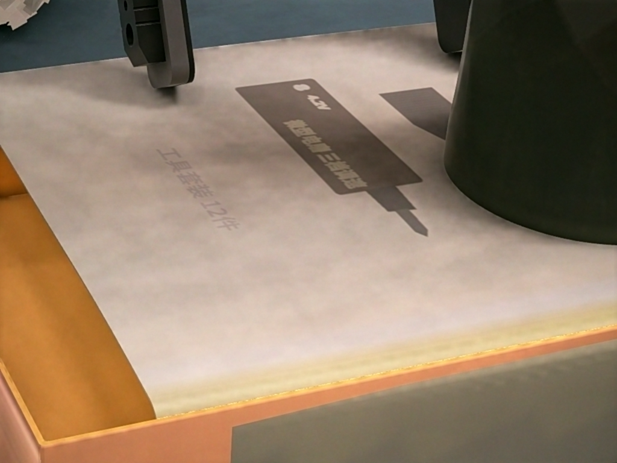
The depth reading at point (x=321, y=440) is 14.4 in.
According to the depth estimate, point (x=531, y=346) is 14.9 in from the camera.
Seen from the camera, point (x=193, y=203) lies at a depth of 16.5 in.
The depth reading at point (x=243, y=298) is 15.1 in.
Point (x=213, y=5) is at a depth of 25.5 in.
